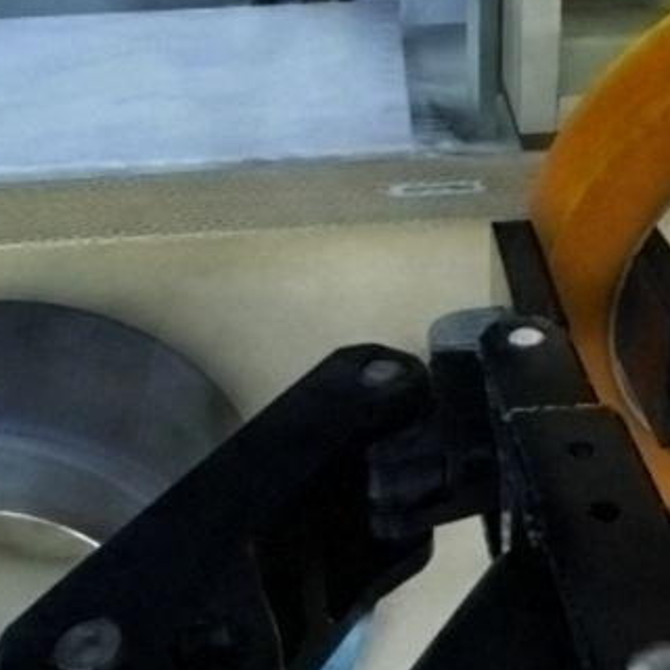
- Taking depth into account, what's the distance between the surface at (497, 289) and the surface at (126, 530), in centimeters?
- Estimated: 7.8 centimeters.
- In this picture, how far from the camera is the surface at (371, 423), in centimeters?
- I'd say 11.4 centimeters.
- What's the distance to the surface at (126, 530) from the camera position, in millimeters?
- 100 millimeters, roughly.
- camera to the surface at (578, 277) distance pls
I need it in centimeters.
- That's 15.3 centimeters.
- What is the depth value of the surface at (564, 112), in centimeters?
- Approximately 32.2 centimeters.
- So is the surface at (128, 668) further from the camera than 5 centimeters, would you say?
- Yes
